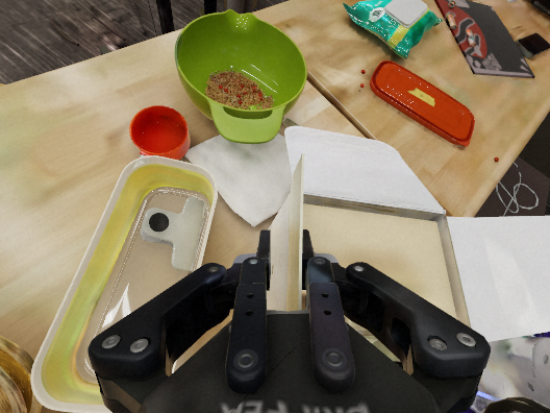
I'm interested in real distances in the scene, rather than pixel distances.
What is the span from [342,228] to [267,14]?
0.537 metres

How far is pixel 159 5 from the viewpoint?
3.748 feet

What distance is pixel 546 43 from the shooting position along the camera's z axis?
758mm

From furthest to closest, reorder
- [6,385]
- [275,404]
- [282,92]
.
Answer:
[282,92] → [6,385] → [275,404]

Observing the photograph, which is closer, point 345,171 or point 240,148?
point 345,171

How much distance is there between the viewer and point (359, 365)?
0.083 metres

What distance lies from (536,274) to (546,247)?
0.082 ft

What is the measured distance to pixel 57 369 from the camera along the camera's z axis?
241 millimetres

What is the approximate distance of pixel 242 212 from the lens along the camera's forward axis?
14.28 inches

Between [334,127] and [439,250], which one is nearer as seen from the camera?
[439,250]

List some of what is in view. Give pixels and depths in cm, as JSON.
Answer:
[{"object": "green bowl", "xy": [229, 29], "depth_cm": 41.2}, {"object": "black phone", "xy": [527, 48], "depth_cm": 72.0}, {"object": "red plastic container lid", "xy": [452, 124], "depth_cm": 52.5}]

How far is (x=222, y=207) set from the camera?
0.372 metres

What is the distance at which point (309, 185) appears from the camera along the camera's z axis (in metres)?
0.237

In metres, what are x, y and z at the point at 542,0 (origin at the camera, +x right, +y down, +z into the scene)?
(0.897, -0.692, 0.843)

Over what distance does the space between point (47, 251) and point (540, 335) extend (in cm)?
88.9

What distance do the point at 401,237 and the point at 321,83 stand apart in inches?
14.81

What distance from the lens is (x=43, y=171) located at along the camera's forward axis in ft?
1.110

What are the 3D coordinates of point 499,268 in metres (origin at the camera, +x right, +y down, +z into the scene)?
(0.194, 0.053, 0.225)
